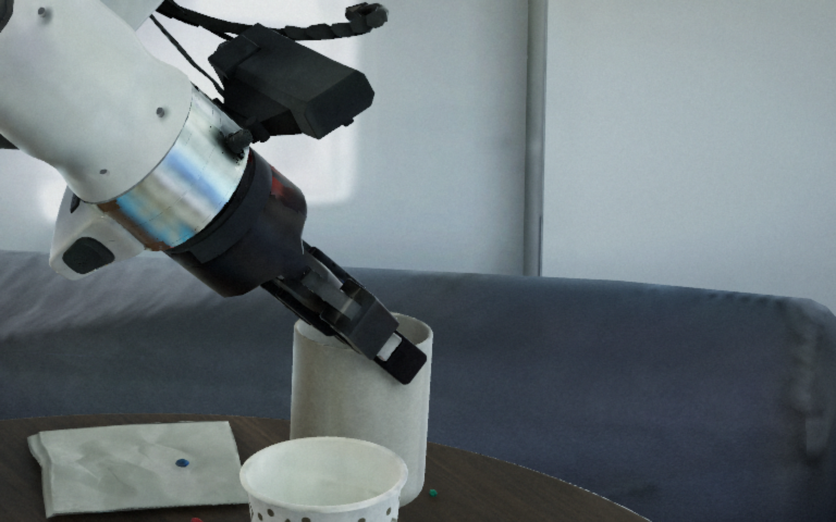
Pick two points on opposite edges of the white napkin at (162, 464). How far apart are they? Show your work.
Physical span ≈ 12.3 cm
Edge pixels: (41, 474), (239, 459)
Apparent span = √((239 − 41)² + (474 − 459)²) = 199 px
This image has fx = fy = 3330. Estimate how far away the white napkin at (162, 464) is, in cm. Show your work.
Distance from the camera = focal length × physical span / apparent span = 3330 × 12.3 / 199 = 205.8 cm
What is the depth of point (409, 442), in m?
1.91
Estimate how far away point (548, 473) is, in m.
2.97
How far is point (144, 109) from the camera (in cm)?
173.5
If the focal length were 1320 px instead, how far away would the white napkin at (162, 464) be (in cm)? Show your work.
Distance from the camera = focal length × physical span / apparent span = 1320 × 12.3 / 199 = 81.6 cm
